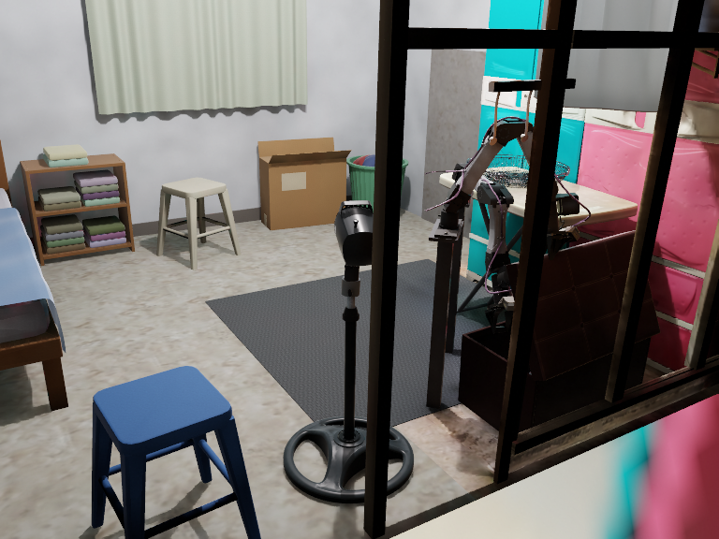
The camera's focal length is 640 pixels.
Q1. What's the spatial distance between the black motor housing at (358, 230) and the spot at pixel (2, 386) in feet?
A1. 5.6 ft

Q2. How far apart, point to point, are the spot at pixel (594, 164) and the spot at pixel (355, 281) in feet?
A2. 4.9 ft

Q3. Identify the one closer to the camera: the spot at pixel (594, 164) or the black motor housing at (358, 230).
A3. The black motor housing at (358, 230)

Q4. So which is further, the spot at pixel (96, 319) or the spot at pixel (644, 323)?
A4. The spot at pixel (96, 319)

